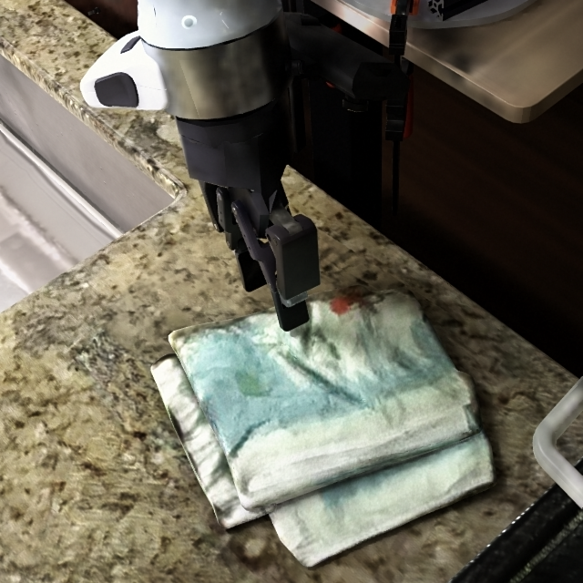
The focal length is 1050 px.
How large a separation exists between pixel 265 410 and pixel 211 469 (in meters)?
0.054

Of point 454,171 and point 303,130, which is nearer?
point 303,130

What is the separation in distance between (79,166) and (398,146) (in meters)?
0.330

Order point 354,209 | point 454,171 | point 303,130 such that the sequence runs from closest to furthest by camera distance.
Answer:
point 303,130 < point 354,209 < point 454,171

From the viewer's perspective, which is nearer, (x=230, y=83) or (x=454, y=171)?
(x=230, y=83)

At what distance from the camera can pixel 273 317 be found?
30.34 inches

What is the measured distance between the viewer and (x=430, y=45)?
1.032m

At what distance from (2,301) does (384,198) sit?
1.163m

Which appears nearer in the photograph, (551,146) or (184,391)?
(184,391)

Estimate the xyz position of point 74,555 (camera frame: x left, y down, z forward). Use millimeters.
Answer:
(140, 170, 678)

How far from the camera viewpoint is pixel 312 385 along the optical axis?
0.727 meters

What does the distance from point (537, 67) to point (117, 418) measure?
535mm

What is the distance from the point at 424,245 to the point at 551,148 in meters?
0.376

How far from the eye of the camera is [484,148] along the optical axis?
7.063 ft

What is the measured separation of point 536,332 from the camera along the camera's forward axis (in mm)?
1846

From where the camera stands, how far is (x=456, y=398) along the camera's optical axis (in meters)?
0.716

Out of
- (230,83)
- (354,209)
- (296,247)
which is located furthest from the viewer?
(354,209)

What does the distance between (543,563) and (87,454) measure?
1.030ft

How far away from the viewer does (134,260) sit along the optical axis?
840 mm

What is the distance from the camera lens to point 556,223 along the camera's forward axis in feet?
6.589

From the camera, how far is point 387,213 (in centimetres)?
205.1

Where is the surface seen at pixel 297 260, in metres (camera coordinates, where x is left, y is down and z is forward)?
(-0.004, -0.020, 0.672)

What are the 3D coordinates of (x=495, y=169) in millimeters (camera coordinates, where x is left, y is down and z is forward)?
(-410, -245, 2112)
